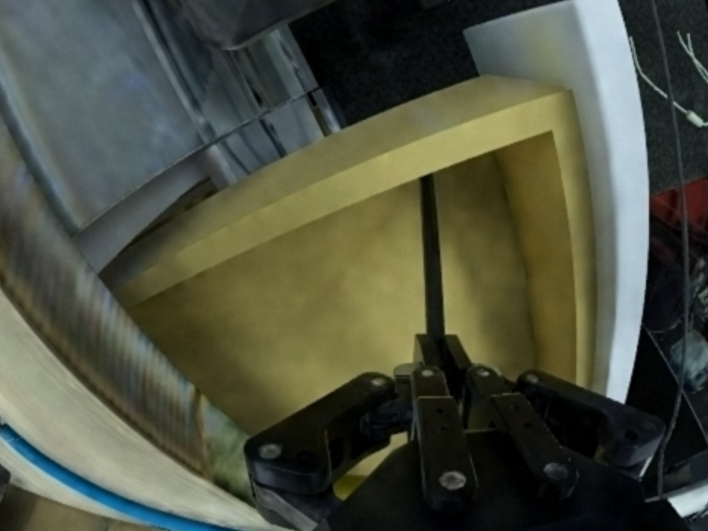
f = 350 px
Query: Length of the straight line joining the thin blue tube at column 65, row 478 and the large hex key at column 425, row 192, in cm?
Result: Somewhere around 31.4 centimeters.
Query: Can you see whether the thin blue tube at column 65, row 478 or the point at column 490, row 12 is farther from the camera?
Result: Probably the point at column 490, row 12.
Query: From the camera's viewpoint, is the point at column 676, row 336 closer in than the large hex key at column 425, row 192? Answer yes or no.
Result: No.
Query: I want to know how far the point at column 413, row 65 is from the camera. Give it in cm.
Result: I'd say 77.6 centimeters.
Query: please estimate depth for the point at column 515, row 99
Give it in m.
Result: I'd estimate 0.114 meters.
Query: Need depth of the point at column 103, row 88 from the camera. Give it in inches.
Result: About 5.7 inches from the camera.
